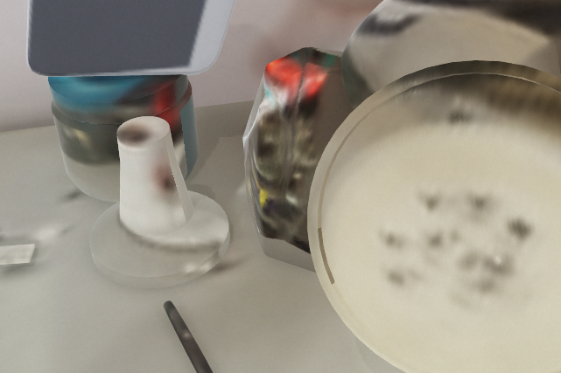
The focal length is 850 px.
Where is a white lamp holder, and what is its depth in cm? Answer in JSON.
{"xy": [190, 231], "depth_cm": 55.1}
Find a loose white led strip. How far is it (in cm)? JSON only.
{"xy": [23, 251], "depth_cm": 56.5}
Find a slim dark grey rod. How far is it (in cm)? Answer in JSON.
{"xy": [204, 371], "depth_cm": 47.7}
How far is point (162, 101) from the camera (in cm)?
57.9
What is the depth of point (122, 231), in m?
0.55
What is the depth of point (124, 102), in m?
0.56
